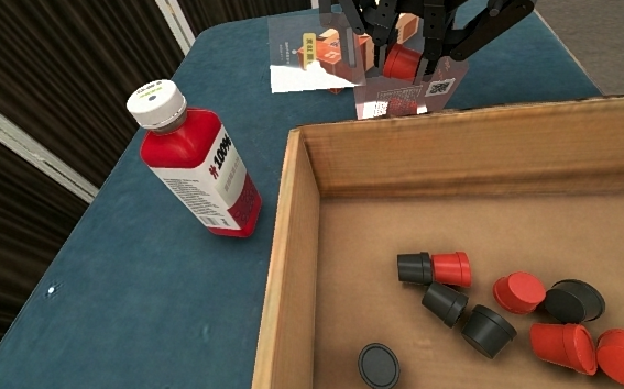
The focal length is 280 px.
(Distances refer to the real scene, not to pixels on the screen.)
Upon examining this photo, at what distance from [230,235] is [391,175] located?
198 mm

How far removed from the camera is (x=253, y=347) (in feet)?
0.879

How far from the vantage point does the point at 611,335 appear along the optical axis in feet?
0.726

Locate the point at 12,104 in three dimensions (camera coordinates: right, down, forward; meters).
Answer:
(-0.665, -0.201, 0.550)

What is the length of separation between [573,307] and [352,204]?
0.632 ft

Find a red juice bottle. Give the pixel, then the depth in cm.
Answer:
(228, 208), 27.5 cm

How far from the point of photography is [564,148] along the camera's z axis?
26.2 centimetres

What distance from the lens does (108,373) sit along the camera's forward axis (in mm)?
271

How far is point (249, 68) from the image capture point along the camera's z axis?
21.57 inches

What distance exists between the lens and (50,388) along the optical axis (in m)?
0.270

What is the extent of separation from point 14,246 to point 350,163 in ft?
2.492

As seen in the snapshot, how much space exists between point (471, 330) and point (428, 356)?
0.042 m

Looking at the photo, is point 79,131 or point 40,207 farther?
point 79,131

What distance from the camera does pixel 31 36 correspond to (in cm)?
53.6

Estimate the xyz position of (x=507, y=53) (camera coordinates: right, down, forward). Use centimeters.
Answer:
(30.3, -22.6, 45.0)

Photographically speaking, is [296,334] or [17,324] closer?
[296,334]

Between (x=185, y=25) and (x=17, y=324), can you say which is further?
(x=185, y=25)

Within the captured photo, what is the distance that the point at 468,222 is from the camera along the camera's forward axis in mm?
304
